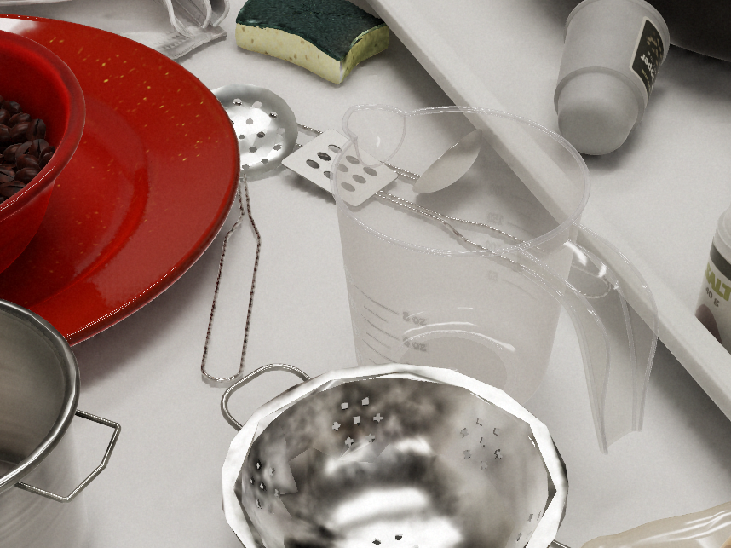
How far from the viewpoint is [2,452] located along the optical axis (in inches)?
20.35

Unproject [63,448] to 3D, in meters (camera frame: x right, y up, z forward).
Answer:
(-0.086, -0.050, 0.447)

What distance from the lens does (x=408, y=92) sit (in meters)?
0.703

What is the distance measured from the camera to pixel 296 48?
2.345 ft

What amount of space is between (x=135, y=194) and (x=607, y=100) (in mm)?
193

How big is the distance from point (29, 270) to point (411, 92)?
201 mm

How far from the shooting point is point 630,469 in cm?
51.4

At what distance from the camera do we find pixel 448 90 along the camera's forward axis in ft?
2.152

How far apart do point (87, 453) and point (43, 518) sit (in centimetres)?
7.7

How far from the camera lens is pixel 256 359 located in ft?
1.832

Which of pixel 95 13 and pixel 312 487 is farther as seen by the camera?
pixel 95 13

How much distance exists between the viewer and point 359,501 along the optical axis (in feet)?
1.611

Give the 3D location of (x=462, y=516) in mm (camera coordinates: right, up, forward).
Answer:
(30, -75, 484)

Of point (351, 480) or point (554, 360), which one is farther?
point (554, 360)

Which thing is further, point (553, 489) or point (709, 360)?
point (709, 360)

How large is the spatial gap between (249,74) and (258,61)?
12 millimetres

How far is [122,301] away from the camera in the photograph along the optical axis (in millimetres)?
547
